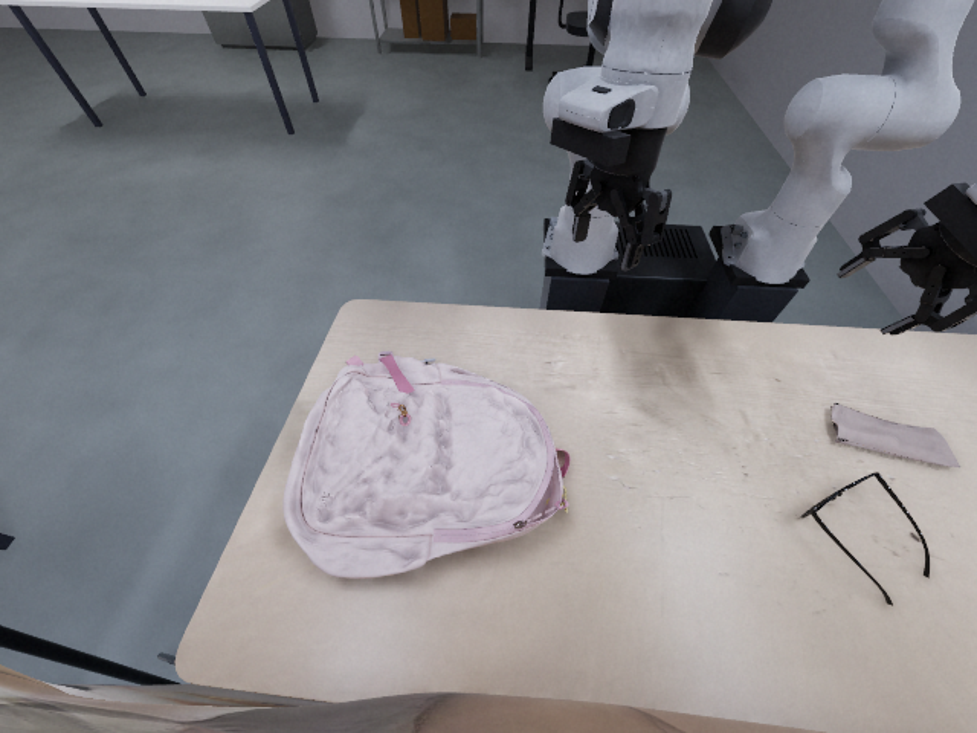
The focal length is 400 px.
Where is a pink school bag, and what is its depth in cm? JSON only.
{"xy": [426, 475], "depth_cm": 61.9}
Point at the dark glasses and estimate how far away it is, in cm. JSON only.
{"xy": [840, 492], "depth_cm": 61.9}
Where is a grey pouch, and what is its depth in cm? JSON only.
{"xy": [846, 419], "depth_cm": 73.4}
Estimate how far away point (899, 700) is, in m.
0.506
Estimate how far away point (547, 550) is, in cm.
60.7
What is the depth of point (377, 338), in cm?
85.4
